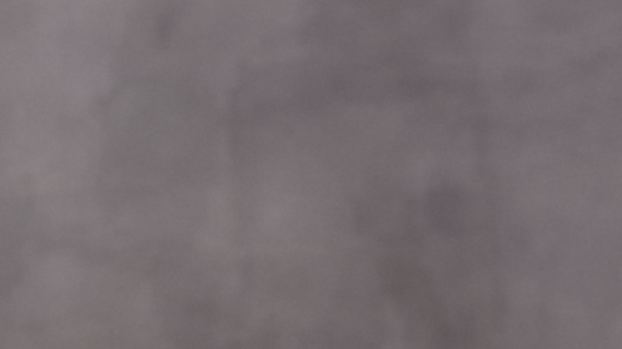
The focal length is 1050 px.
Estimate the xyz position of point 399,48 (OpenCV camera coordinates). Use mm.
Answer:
(2, -2, 20)

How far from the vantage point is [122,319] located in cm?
1.9

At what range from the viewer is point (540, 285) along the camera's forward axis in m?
0.020

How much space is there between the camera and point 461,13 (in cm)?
2.1

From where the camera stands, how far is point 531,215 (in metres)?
0.020

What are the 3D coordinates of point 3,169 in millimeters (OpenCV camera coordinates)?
(-6, 0, 19)

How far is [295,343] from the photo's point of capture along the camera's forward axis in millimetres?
19

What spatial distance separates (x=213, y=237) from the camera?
0.019m

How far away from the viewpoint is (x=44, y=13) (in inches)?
0.77

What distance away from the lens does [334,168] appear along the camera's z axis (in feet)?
0.064

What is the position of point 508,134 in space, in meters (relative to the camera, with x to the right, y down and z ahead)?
(0.004, -0.001, 0.020)

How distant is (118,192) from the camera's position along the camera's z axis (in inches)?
0.75
